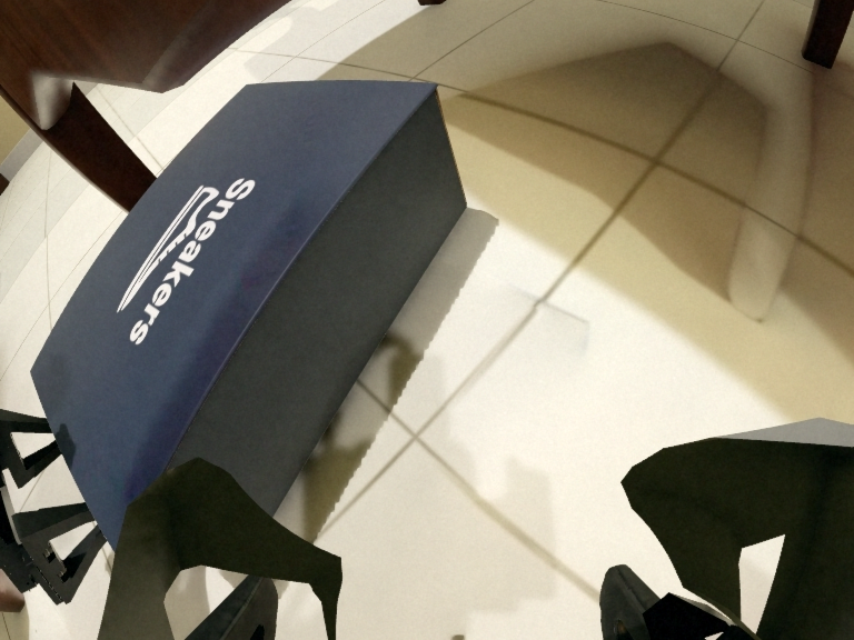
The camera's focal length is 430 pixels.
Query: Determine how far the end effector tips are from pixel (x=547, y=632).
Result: 14.3 cm.
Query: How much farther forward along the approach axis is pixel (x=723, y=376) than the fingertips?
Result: 12.7 cm.
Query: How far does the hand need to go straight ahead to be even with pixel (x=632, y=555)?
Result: 6.3 cm.
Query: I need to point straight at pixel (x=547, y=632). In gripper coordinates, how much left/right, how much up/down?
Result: Right: 6.2 cm and down: 12.3 cm.
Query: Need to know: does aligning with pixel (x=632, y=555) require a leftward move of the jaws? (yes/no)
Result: No.
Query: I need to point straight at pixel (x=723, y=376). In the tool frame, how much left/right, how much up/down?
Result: Right: 18.0 cm and down: 1.4 cm.
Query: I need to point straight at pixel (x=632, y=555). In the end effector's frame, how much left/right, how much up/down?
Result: Right: 10.9 cm and down: 8.8 cm.
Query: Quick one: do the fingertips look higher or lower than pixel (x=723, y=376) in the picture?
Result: Lower.
